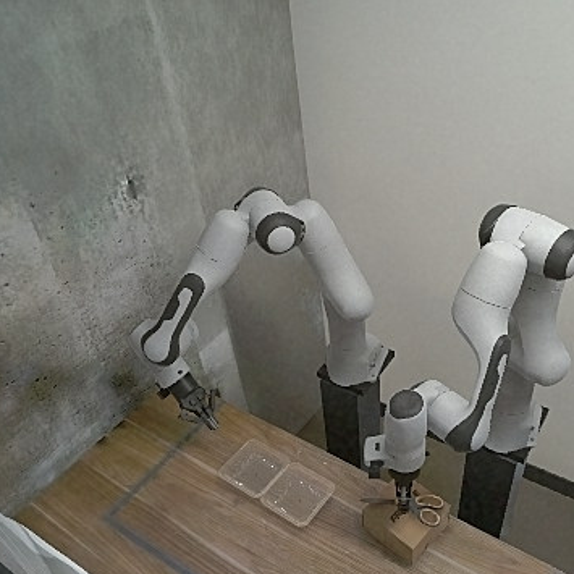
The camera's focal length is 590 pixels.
the clear clamshell container at (312, 493) longest visible dimension (cm): 29
viewer distance to the brown cardboard box at (403, 532) (cm): 139
